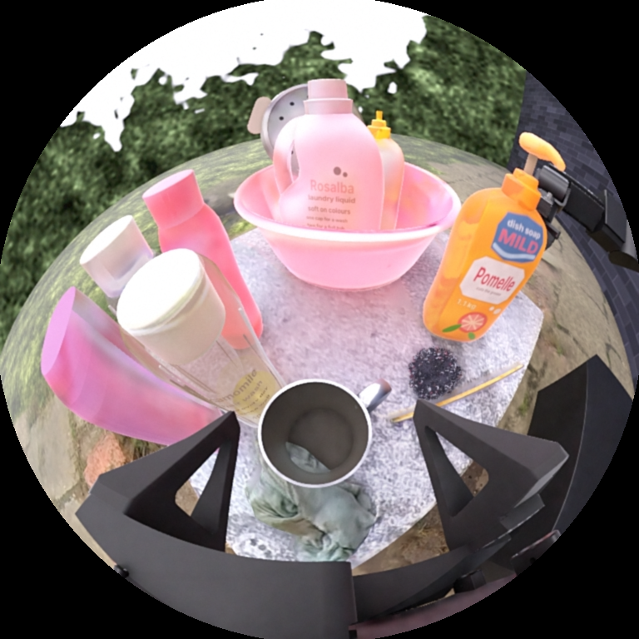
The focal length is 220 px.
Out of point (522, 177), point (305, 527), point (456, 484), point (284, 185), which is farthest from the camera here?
point (284, 185)

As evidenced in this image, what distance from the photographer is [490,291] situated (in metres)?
0.187

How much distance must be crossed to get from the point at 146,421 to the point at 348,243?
229 millimetres

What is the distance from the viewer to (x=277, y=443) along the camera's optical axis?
0.177 m

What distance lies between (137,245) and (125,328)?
7.0cm

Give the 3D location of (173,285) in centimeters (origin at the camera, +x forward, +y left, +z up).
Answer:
(7.5, 5.8, 1.3)

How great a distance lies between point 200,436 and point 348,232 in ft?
0.629

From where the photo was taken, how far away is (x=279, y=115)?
0.251 m

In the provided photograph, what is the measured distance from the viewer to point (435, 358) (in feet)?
0.737

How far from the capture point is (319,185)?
261mm

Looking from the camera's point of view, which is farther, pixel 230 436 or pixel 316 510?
pixel 316 510

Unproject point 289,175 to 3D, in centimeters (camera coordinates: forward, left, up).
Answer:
(28.6, 4.6, 21.7)

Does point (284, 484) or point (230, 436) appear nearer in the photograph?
point (230, 436)

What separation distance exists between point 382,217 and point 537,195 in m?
0.271

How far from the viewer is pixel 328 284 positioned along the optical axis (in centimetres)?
31.7

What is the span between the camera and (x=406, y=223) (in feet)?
1.303

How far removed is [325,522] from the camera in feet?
0.487
